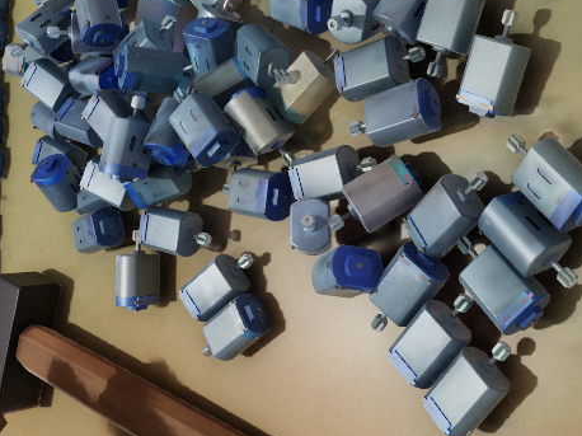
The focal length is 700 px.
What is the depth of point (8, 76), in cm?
43.4
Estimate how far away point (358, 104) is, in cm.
28.4
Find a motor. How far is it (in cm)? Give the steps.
Pixel: (229, 343)
Opposite edges: (219, 311), (247, 347)
Size in the image = sqrt((247 - 219)^2 + (347 - 311)^2) = 46 px
True size: about 1.9 cm
Depth = focal length * true size / size in the image = 700 * 1.9 / 46 = 28.9 cm
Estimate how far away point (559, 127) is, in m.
0.237
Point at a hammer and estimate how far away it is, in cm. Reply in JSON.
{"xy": [17, 300], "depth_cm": 36.2}
